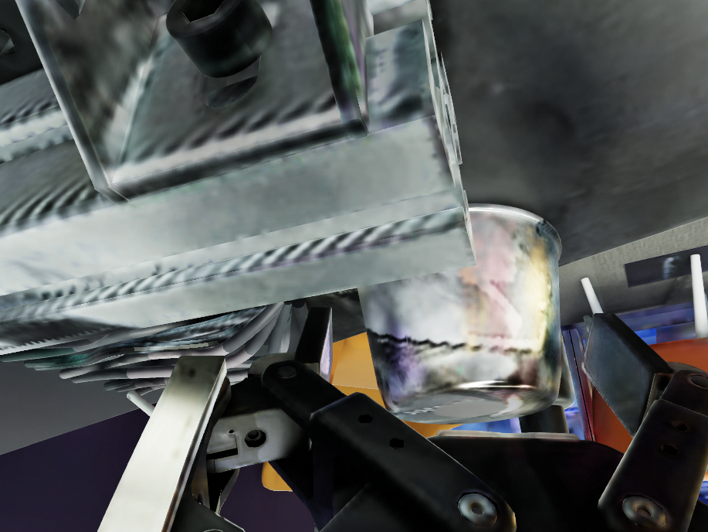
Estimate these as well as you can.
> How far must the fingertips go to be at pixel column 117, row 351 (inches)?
Roughly 5.5 inches.
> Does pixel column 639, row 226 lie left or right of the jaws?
Confirmed: right.
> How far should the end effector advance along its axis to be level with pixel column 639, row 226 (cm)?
0.7 centimeters more.
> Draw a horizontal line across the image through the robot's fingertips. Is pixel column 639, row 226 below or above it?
Pixel column 639, row 226 appears above the robot's fingertips in the image.
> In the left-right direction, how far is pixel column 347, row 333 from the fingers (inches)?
Around 1.7 inches left.
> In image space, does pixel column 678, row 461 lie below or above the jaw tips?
In the picture, pixel column 678, row 461 is below the jaw tips.
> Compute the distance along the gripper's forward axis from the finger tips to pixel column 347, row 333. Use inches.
2.6 inches.
